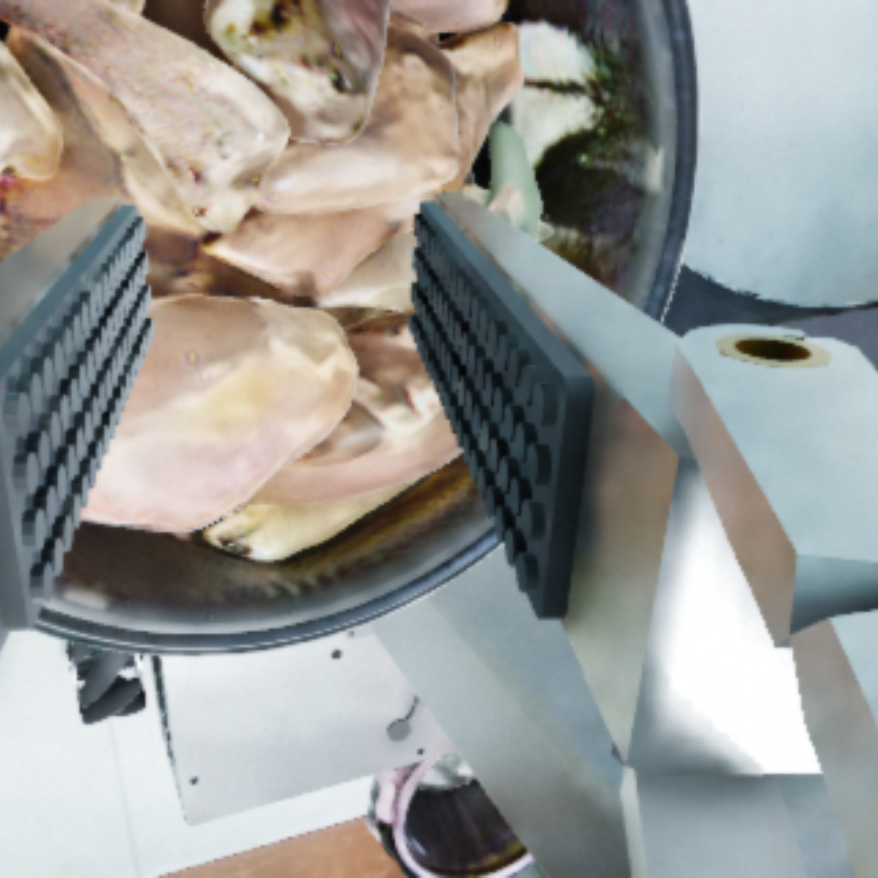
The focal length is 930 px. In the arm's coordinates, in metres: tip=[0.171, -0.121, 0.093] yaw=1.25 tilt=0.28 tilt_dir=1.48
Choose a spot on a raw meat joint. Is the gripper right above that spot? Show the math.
Raw meat joint: pixel (204, 138)
Where the gripper would land: (134, 183)
Offset right in the picture ≈ 0.016 m
Offset up in the picture ≈ 0.013 m
Picture right, in the arm's axes = (cos(yaw), sin(yaw)) = (cos(1.25), sin(1.25)) = (0.315, 0.949)
Picture up, in the arm's axes = (-sin(yaw), cos(yaw)) = (-0.949, 0.315)
Move = offset right × picture right + offset up × picture up = 0.016 × (0.315, 0.949) + 0.013 × (-0.949, 0.315) = (-0.007, 0.019) m
New position = tip + move = (0.171, -0.121) + (-0.007, 0.019) = (0.164, -0.102) m
Distance to move = √((-0.007)² + 0.019²) = 0.02025 m
Lined up (within 0.02 m)? 0.02025 ≥ 0.02, so no
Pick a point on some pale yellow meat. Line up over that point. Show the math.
Pale yellow meat: pixel (300, 522)
Where the gripper would land: (134, 183)
Offset right in the picture ≈ 0.050 m
Offset up in the picture ≈ -0.118 m
Picture right, in the arm's axes = (cos(yaw), sin(yaw)) = (cos(1.25), sin(1.25)) = (0.315, 0.949)
Picture up, in the arm's axes = (-sin(yaw), cos(yaw)) = (-0.949, 0.315)
Move = offset right × picture right + offset up × picture up = 0.050 × (0.315, 0.949) + (-0.118) × (-0.949, 0.315) = (0.128, 0.010) m
New position = tip + move = (0.171, -0.121) + (0.128, 0.010) = (0.299, -0.111) m
Distance to move = √(0.128² + 0.010²) = 0.128 m
Lined up to begin with (within 0.02 m)? 0.128 ≥ 0.02, so no
